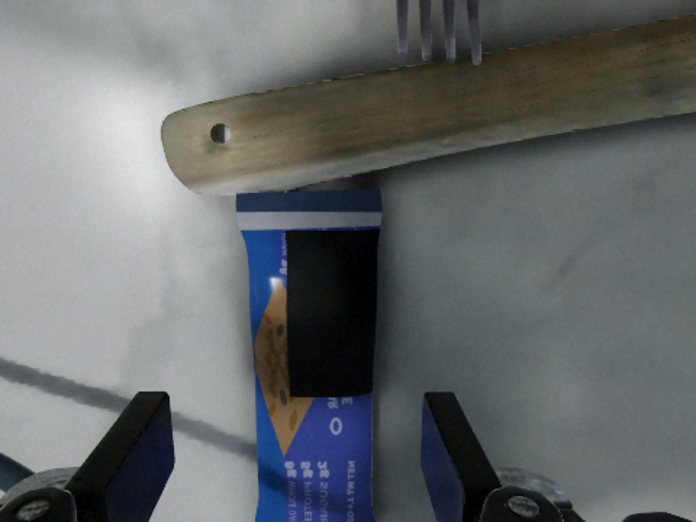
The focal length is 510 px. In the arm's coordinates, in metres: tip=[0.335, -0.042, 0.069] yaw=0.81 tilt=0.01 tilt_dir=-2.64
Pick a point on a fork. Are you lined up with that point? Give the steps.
Fork: at (476, 45)
Going straight down, the gripper lands at: (307, 340)
Offset right in the image ≈ 0.043 m
Offset up in the image ≈ 0.090 m
Image right, in the arm's axes = (cos(yaw), sin(yaw)) = (cos(0.81), sin(0.81)) = (0.689, 0.724)
Image up, in the arm's axes = (-sin(yaw), cos(yaw)) = (-0.724, 0.689)
Move = offset right · image right + offset up · image up = 0.043 · (0.689, 0.724) + 0.090 · (-0.724, 0.689) = (-0.036, 0.093) m
Goal = tip + move = (0.335, -0.042) + (-0.036, 0.093) = (0.299, 0.051) m
Length of the move = √((-0.036)² + 0.093²) = 0.100 m
Lined up (within 0.02 m)? 0.100 ≥ 0.02, so no
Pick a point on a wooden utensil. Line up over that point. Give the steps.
Wooden utensil: at (551, 83)
Going straight down, the gripper lands at: (307, 340)
Offset right in the image ≈ 0.080 m
Offset up in the image ≈ 0.087 m
Image right, in the arm's axes = (cos(yaw), sin(yaw)) = (cos(0.81), sin(0.81)) = (0.689, 0.724)
Image up, in the arm's axes = (-sin(yaw), cos(yaw)) = (-0.724, 0.689)
Move = offset right · image right + offset up · image up = 0.080 · (0.689, 0.724) + 0.087 · (-0.724, 0.689) = (-0.008, 0.118) m
Goal = tip + move = (0.335, -0.042) + (-0.008, 0.118) = (0.327, 0.076) m
Length of the move = √((-0.008)² + 0.118²) = 0.118 m
Lined up before the move (within 0.02 m)? 0.118 ≥ 0.02, so no
